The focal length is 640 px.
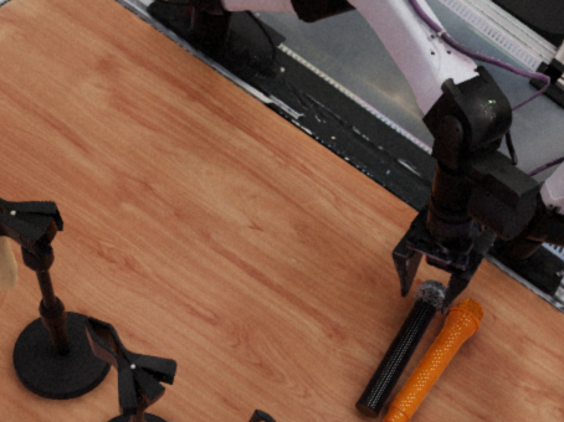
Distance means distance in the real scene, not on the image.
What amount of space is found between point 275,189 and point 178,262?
197mm

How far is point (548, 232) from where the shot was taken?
2.956 feet

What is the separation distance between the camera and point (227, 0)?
983 millimetres

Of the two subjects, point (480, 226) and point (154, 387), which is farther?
point (480, 226)

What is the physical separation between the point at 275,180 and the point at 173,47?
0.286 m

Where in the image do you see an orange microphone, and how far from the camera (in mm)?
[437,360], 847 mm

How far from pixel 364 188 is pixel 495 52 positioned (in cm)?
47.4

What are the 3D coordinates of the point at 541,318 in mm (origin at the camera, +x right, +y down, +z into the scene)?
(415, 169, 971)

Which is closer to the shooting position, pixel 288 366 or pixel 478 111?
pixel 478 111

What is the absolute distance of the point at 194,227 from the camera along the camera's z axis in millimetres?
929

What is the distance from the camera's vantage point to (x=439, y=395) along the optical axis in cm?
86.0

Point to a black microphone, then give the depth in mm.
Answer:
(418, 320), 872 mm

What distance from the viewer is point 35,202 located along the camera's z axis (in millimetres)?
539

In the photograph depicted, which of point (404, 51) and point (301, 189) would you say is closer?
point (404, 51)

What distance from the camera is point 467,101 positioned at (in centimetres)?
68.0

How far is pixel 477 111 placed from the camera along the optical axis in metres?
0.678

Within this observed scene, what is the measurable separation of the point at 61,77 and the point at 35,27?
100mm

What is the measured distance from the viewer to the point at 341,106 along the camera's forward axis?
1.118 m

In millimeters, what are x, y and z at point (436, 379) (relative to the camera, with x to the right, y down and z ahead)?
(214, 231, 842)
